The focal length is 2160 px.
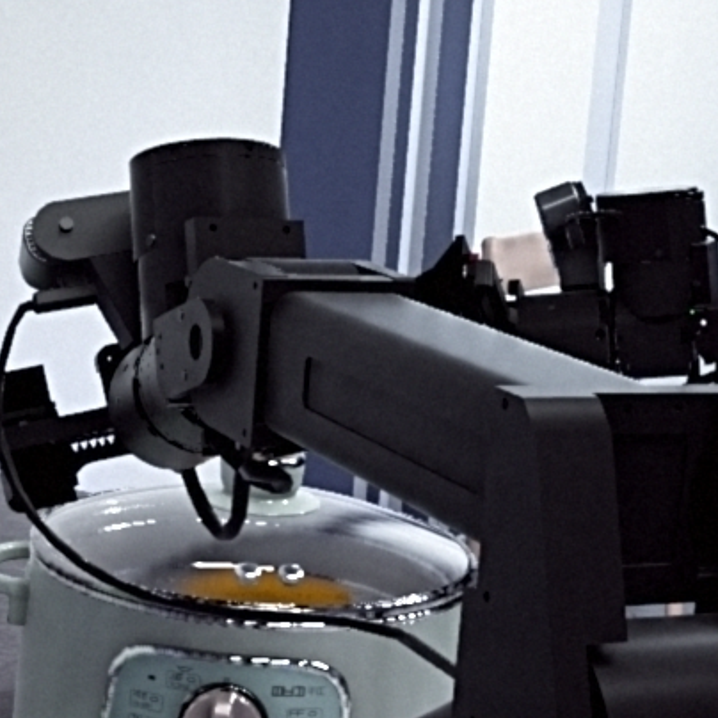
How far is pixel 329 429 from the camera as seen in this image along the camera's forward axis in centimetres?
68.4

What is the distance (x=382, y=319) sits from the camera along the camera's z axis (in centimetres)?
68.4

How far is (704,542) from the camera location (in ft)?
1.936

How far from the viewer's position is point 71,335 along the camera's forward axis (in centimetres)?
217.9

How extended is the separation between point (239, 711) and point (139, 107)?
128.8 centimetres

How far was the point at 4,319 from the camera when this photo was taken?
6.793 ft

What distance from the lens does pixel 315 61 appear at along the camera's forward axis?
8.365ft

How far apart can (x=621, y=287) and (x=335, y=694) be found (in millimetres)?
369

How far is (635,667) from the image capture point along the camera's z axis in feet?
1.782

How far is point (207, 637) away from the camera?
40.68 inches

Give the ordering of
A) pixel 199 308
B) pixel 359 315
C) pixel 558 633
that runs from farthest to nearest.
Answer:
pixel 199 308 → pixel 359 315 → pixel 558 633

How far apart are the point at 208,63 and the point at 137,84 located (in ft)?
0.465

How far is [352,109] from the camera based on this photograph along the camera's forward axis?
2.654 metres

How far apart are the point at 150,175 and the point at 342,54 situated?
180.6cm

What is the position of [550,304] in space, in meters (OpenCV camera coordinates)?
(0.116, -0.033, 1.314)

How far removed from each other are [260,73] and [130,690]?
1481 mm

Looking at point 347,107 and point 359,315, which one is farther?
point 347,107

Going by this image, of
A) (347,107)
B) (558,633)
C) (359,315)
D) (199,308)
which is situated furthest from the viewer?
(347,107)

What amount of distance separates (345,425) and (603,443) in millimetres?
149

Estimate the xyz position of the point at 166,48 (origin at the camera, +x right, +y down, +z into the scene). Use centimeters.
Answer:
(-20.2, -32.5, 226.0)

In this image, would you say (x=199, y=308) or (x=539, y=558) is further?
(x=199, y=308)

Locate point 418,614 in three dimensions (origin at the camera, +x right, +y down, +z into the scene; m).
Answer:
(0.030, 0.127, 1.068)

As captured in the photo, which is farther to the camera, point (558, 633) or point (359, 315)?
point (359, 315)
